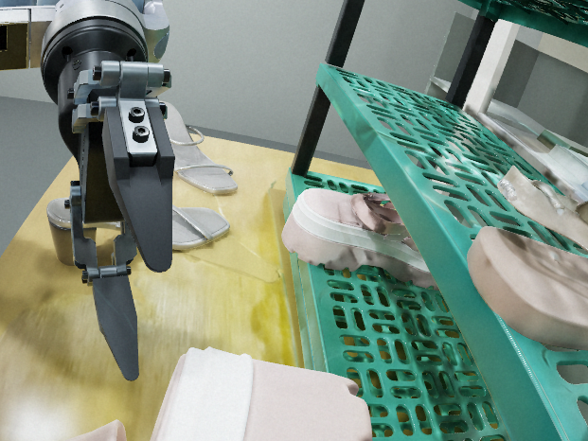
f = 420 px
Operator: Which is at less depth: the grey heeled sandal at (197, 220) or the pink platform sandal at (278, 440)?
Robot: pink platform sandal
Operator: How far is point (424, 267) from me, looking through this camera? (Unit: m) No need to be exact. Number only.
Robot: 0.51
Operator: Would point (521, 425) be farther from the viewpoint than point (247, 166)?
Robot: Nope
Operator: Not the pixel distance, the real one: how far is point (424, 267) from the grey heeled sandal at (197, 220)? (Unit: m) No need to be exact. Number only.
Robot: 0.33
